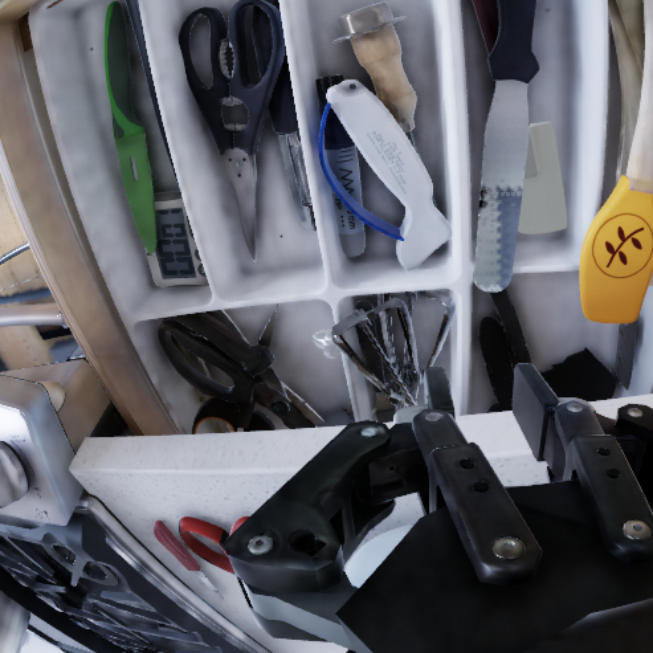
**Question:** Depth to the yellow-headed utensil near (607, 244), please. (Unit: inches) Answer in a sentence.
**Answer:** From the viewpoint of this photo, the yellow-headed utensil near (607, 244) is 10.0 in away.

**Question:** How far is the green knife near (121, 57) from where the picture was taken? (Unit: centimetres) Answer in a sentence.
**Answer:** Along the camera's viewing axis, the green knife near (121, 57) is 26.7 cm out.

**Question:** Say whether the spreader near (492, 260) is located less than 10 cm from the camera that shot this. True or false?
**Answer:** false

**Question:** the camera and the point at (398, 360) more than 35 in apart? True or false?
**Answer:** false

